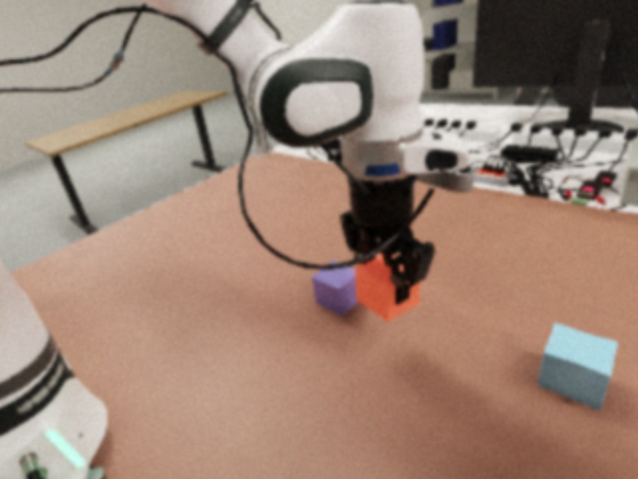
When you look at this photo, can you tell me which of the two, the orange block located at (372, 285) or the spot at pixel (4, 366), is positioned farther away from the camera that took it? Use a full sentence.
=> Of the orange block located at (372, 285) and the spot at pixel (4, 366), the more distant from the viewpoint is the orange block located at (372, 285).
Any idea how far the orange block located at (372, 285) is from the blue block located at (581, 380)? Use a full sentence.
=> Taking depth into account, the orange block located at (372, 285) and the blue block located at (581, 380) are 25.2 centimeters apart.
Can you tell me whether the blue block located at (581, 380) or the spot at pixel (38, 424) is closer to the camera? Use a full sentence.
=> The blue block located at (581, 380) and the spot at pixel (38, 424) differ in depth, and the closer of them is the spot at pixel (38, 424).
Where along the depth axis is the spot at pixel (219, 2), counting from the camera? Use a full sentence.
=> Measured from the camera, the spot at pixel (219, 2) is 38.3 centimeters away.
